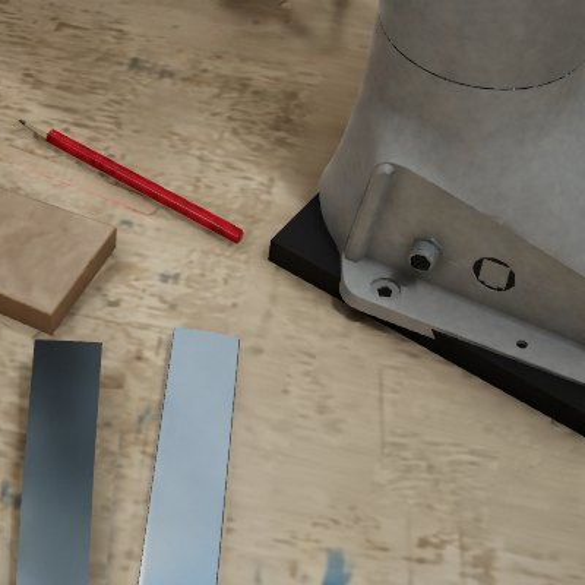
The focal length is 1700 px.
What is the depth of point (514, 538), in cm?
84.4
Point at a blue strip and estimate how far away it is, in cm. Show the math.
Location: (195, 451)
Opposite edges: (156, 456), (228, 462)
Apparent size = sqrt((228 - 156)^2 + (462 - 456)^2) = 72 px
Actual size: about 3.6 cm
Depth = focal length * actual size / apparent size = 1700 * 3.6 / 72 = 85.0 cm
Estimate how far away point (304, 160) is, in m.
1.02
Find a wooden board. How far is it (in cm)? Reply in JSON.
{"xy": [22, 281], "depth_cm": 92.8}
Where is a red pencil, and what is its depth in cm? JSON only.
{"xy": [119, 176], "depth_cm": 100.0}
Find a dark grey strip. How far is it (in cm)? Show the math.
Location: (53, 484)
Opposite edges: (25, 461), (93, 465)
Apparent size = sqrt((93 - 25)^2 + (465 - 461)^2) = 68 px
Actual size: about 3.4 cm
Depth = focal length * actual size / apparent size = 1700 * 3.4 / 68 = 85.0 cm
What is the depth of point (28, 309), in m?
0.92
